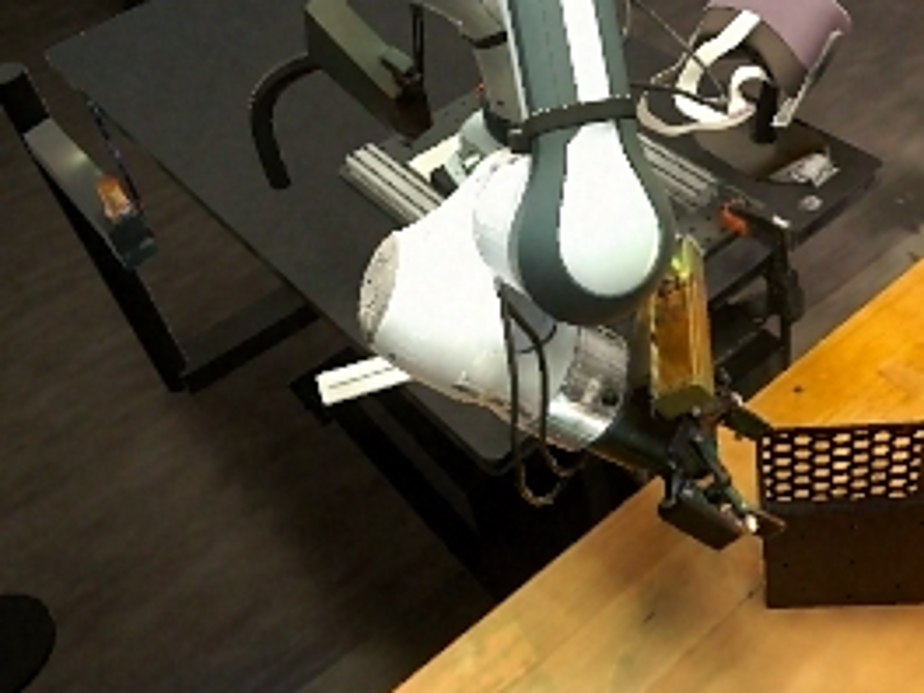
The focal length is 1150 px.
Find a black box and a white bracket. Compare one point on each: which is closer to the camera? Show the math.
Black box: pixel (869, 533), depth ≈ 84.5 cm
White bracket: pixel (383, 376), depth ≈ 118.4 cm
Comparison: 84.5 < 118.4
Answer: black box
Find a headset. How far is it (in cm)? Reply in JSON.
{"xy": [806, 50], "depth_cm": 123.9}
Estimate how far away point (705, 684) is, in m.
0.886
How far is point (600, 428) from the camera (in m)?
0.762
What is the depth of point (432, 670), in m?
0.921
